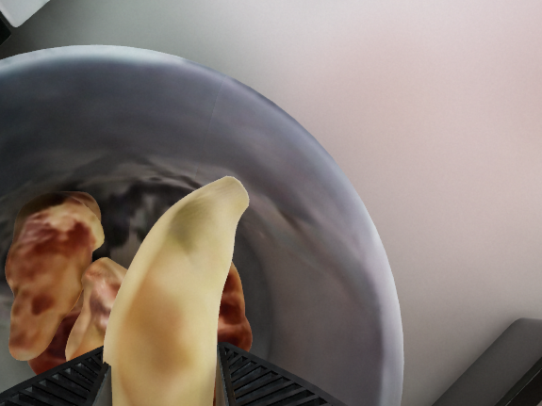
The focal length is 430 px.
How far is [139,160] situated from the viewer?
232mm

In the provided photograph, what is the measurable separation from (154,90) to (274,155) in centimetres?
5.4

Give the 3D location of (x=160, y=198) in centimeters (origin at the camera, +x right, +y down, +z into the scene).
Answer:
(-6.9, -0.3, 26.0)

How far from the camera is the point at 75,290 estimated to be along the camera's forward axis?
0.20 m

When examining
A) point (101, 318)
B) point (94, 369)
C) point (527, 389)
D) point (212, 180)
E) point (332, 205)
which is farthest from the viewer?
point (527, 389)

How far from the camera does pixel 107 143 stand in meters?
0.21

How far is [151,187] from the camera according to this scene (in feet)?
0.85

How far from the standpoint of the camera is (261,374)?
9.4cm

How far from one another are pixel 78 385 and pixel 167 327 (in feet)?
0.07

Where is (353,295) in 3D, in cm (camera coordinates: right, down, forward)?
(3.1, 3.7, 17.6)

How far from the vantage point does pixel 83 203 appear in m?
0.23

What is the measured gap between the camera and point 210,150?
0.20 metres

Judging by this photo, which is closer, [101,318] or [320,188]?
[320,188]

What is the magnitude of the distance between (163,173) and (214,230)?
15.4 cm

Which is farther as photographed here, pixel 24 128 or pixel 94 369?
pixel 24 128

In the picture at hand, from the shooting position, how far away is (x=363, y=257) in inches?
6.47

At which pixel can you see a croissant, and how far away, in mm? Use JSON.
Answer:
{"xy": [46, 263], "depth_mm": 191}

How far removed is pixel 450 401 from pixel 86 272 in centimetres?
32.3
